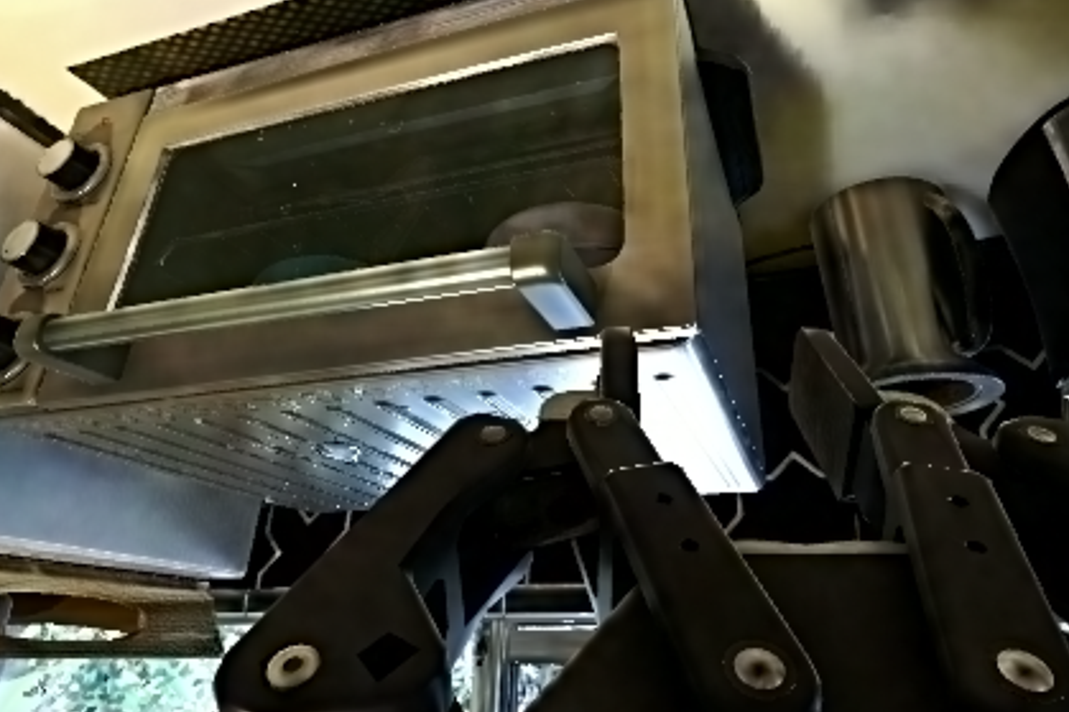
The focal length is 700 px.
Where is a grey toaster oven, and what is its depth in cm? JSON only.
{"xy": [440, 284], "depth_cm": 26.4}
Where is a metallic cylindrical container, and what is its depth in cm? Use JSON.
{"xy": [889, 312], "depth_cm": 55.4}
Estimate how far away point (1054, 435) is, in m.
0.115
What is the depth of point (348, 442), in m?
0.418
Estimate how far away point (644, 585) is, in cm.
8.4
